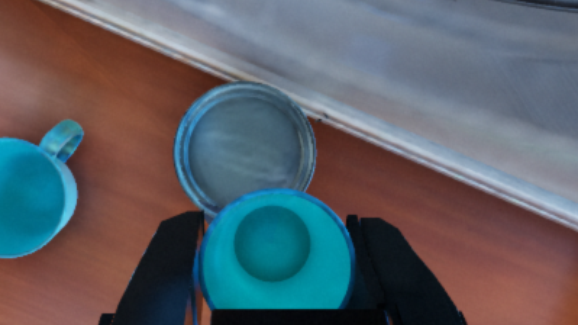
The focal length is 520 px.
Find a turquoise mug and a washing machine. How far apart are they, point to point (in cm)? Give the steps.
Turquoise mug: at (21, 183), depth ≈ 28.8 cm
Washing machine: at (562, 95), depth ≈ 17.8 cm
Gap across the image ≈ 23.3 cm
Depth gap = 28.8 - 17.8 = 11.0 cm
Total distance = √(gap across the image² + depth gap²) = √(23.3² + 11.0²) = 25.8 cm
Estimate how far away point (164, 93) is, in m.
0.29
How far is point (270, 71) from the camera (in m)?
0.25
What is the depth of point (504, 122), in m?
0.19
